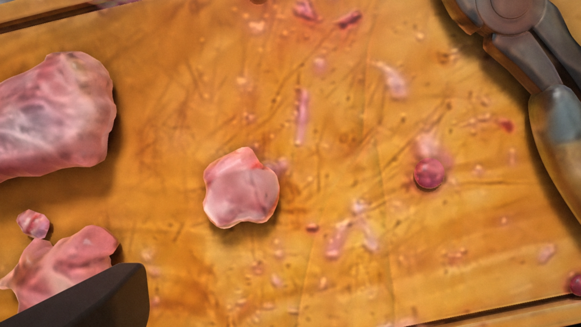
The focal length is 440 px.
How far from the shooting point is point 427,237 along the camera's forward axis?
0.180 meters

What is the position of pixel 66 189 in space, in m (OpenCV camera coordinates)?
(-0.093, 0.011, 0.184)

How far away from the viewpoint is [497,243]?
0.588 feet

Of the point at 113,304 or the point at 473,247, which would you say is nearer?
the point at 113,304

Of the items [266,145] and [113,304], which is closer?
[113,304]

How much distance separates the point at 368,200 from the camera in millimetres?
180

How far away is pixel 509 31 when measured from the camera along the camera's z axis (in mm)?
163

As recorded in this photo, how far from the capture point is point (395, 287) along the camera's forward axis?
0.181 meters

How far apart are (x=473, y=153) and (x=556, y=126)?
0.030 m

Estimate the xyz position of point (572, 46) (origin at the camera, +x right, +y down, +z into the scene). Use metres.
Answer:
(0.104, -0.043, 0.163)

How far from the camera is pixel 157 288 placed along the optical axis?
0.184 m

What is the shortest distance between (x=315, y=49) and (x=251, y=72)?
0.090ft

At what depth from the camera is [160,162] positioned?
0.598 ft

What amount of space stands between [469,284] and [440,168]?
0.049 metres

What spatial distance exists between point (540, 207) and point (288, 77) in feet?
0.376

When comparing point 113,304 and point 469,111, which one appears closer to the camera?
point 113,304

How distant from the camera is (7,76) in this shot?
183 mm
